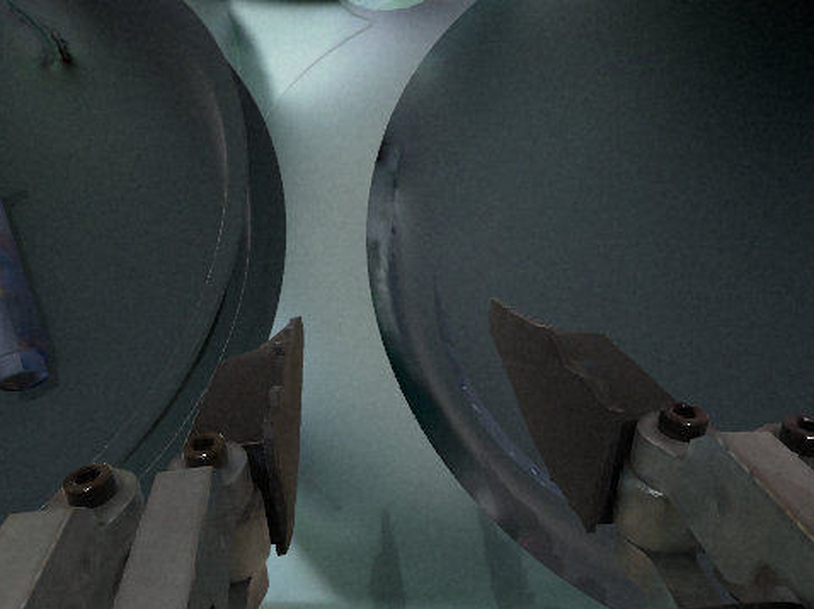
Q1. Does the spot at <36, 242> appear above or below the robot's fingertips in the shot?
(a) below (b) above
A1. (b) above

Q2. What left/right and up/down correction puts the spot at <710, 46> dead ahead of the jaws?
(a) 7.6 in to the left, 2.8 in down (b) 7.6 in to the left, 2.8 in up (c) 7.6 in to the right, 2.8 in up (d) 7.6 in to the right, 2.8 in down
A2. (c) 7.6 in to the right, 2.8 in up

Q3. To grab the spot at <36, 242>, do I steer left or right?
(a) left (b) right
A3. (a) left

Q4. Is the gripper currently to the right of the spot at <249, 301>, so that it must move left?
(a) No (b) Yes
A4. (b) Yes

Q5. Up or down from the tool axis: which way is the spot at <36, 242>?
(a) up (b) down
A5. (b) down

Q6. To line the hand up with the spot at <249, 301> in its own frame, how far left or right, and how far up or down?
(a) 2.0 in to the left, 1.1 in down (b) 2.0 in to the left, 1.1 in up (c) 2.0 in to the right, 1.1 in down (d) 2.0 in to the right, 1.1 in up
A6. (a) 2.0 in to the left, 1.1 in down

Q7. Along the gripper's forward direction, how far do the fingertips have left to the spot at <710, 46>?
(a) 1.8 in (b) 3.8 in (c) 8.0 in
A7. (c) 8.0 in

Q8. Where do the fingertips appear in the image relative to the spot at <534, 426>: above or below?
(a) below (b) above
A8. (b) above

